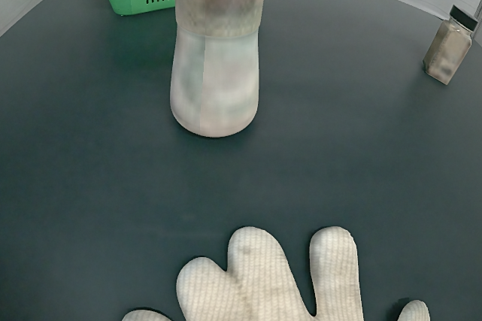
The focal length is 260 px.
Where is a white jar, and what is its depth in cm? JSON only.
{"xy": [231, 84], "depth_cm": 15.0}
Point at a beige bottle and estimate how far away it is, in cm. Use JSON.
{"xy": [444, 42], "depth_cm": 21.8}
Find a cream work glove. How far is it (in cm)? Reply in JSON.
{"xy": [249, 314], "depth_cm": 10.6}
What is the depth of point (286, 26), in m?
0.30
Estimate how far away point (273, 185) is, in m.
0.17
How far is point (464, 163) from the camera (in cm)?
17.3
